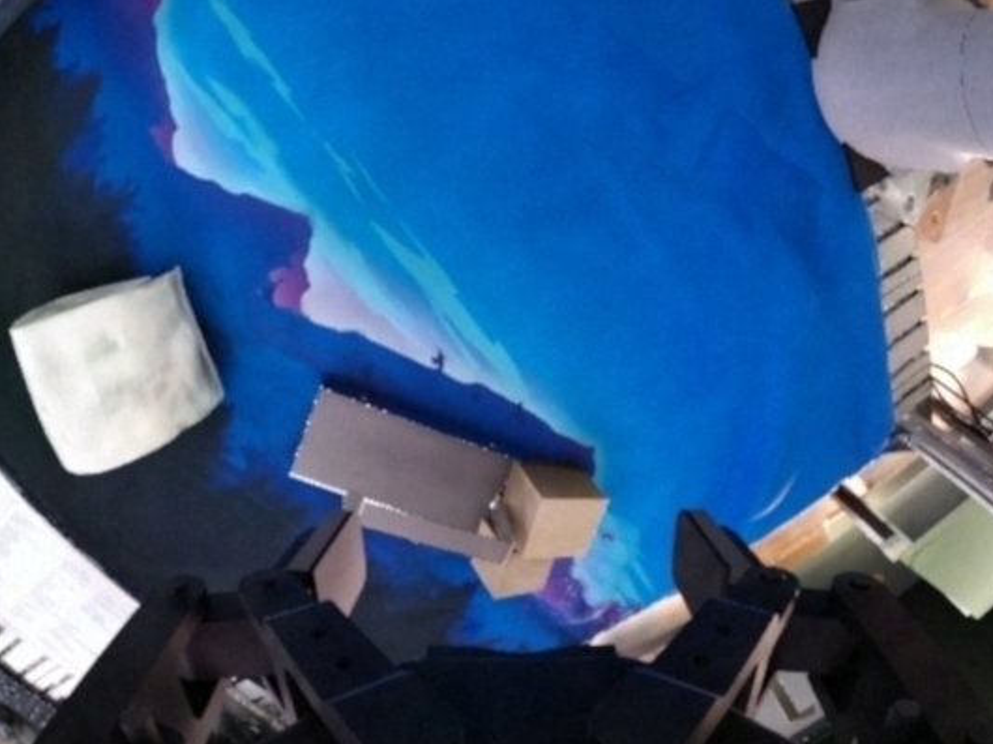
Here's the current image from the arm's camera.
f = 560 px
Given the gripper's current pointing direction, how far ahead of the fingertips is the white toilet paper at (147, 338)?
6.7 in
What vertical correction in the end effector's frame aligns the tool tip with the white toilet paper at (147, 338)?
up 1.9 in
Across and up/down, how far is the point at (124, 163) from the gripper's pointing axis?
left 11.0 in / up 6.9 in
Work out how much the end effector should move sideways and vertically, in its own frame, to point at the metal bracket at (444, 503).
left 2.4 in / down 4.3 in
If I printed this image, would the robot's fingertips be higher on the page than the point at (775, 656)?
yes
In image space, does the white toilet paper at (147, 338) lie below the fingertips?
no
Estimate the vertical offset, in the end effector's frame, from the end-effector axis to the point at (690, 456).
down 3.2 in
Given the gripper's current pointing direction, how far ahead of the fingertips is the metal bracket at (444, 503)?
11.8 in
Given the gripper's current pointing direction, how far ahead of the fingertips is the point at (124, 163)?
7.7 in
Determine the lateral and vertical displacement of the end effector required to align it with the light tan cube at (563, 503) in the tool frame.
right 1.4 in / down 3.6 in
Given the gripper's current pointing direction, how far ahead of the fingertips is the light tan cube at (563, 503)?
9.9 in
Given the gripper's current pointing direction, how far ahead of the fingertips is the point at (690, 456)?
13.4 in
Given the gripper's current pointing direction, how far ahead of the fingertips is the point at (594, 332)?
11.5 in
